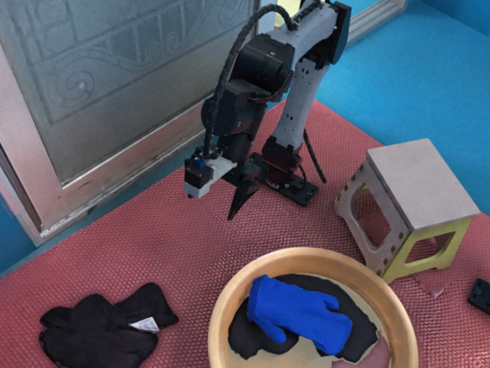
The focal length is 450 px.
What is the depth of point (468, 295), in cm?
101.7
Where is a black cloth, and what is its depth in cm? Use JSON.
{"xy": [113, 329], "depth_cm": 87.1}
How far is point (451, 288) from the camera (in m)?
1.03
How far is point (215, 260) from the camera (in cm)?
100.3
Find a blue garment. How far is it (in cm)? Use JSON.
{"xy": [291, 303], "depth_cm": 84.7}
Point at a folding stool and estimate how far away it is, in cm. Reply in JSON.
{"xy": [412, 166], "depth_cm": 94.6}
